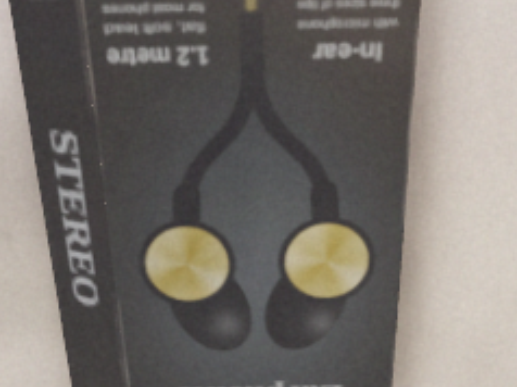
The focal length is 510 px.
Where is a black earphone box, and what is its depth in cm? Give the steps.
Position in the image: (257, 48)
Endpoints: (23, 90), (414, 90)
Apparent size = 414 − 23 = 391 px
Physical size ≈ 8.8 cm
Depth = focal length × physical size ÷ apparent size = 510 × 8.8 ÷ 391 = 11.5 cm
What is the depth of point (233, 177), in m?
0.118
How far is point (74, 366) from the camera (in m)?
0.141
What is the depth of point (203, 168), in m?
0.117
